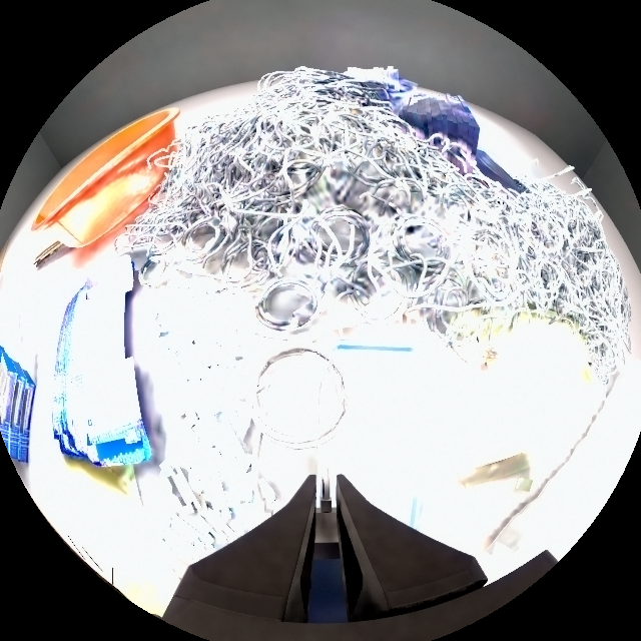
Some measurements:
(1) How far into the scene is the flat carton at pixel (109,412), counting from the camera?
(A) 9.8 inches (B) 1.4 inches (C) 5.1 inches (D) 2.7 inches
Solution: (C)
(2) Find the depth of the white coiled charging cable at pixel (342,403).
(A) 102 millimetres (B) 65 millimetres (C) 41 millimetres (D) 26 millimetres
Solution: (A)
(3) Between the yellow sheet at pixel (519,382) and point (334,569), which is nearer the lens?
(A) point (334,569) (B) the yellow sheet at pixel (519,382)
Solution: (A)
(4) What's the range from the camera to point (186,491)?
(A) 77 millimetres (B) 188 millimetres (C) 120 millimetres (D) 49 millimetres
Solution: (C)
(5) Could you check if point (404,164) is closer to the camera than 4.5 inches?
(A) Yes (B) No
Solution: (B)
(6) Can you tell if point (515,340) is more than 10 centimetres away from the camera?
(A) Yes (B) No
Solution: (A)
